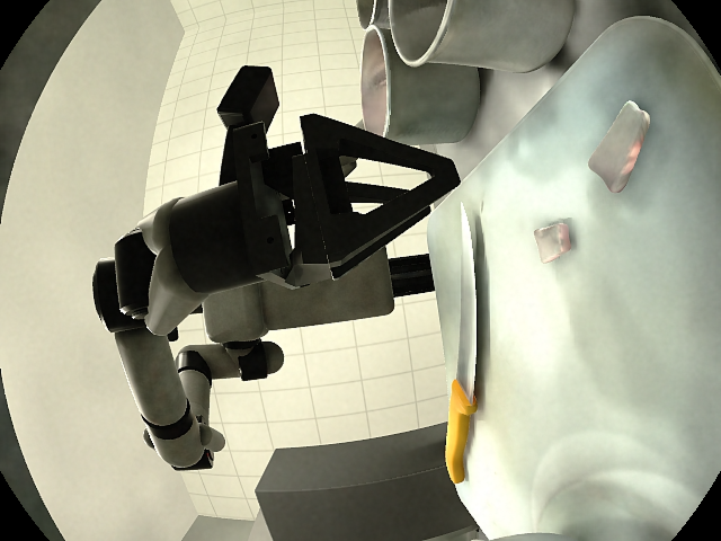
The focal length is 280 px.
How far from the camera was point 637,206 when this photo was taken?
0.075 metres

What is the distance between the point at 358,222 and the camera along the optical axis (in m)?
0.108

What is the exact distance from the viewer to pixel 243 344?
0.544 metres

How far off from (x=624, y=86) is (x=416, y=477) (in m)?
1.590

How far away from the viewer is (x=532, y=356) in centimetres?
16.2

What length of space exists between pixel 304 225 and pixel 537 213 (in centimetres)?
13.4

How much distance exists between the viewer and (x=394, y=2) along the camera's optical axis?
0.507 ft

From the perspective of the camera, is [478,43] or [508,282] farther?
[508,282]

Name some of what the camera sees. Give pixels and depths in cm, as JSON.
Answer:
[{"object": "knife", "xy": [460, 432], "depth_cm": 26.1}]

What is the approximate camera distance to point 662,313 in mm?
65

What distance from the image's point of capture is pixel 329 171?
11.5cm

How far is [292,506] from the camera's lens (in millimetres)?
1089

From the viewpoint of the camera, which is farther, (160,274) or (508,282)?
(508,282)

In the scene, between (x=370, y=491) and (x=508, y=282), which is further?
(x=370, y=491)

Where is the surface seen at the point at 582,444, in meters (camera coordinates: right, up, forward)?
(0.127, -0.099, 0.105)

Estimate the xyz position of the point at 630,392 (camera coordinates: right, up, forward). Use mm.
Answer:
(124, -56, 79)

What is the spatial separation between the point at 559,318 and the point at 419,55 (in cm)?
19.7

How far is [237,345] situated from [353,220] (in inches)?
20.87
